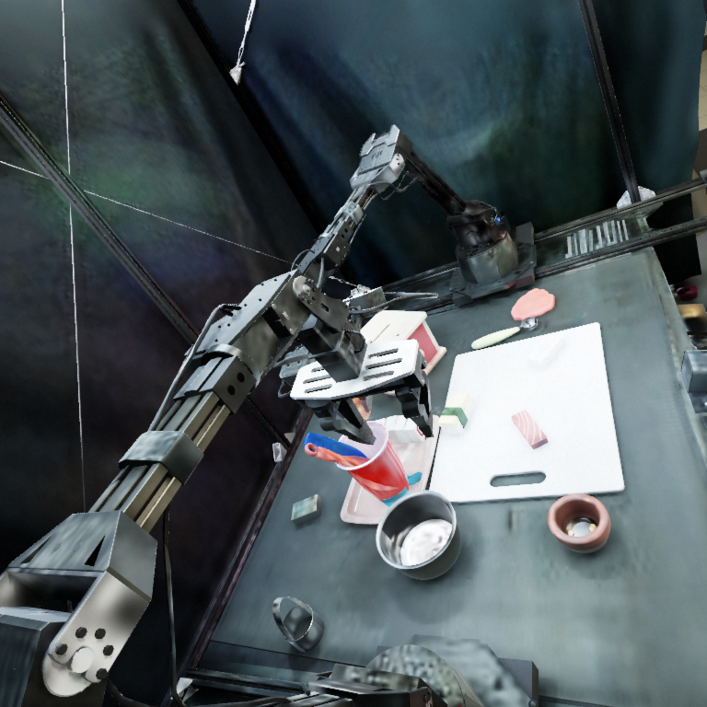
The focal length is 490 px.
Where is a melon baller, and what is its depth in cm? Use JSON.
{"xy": [531, 322], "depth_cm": 97.1}
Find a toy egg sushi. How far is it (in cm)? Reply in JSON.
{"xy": [456, 409], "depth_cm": 83.0}
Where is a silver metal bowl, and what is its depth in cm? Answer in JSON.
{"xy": [420, 531], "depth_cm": 72.5}
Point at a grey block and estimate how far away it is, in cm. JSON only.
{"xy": [306, 514], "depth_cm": 85.6}
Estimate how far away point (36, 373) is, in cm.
66.8
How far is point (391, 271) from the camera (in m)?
1.435
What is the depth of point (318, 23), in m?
1.060
